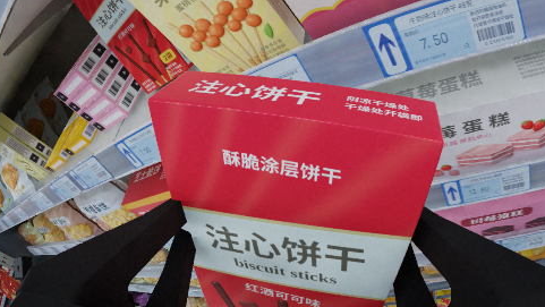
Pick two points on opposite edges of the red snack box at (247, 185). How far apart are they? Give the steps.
Physical size ≈ 8.1 cm
Opposite edges: (159, 153), (409, 243)
Size in pixels = √((409 − 159)² + (243 − 153)²) = 266 px
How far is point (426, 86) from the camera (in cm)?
27.0
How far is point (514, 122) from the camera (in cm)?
23.9
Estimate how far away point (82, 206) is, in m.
0.574
